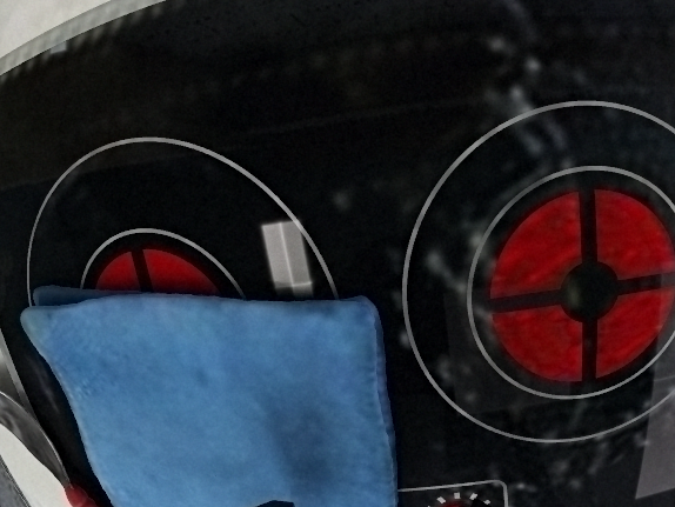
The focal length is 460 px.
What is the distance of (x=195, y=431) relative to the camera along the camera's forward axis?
0.393 feet

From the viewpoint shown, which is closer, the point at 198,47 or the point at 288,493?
the point at 198,47

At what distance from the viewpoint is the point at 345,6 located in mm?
92

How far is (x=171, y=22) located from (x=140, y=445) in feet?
0.39

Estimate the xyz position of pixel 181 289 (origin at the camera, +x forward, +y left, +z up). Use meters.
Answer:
(0.117, 0.041, -0.009)

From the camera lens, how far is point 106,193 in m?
0.11

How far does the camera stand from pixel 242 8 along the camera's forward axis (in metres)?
0.10

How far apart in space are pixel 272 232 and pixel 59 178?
0.224 feet

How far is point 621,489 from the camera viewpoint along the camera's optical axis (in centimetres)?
11.2

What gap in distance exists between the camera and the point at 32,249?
0.409 ft

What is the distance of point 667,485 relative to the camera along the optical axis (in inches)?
4.28

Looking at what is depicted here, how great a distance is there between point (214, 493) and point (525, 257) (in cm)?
11.3

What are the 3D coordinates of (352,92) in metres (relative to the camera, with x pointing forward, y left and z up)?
(0.097, -0.003, 0.035)

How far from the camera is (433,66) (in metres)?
0.09

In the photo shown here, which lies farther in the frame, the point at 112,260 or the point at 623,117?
the point at 112,260

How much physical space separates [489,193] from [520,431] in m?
0.07

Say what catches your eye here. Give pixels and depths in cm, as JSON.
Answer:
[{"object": "blue cloth", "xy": [222, 441], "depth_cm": 11.9}]
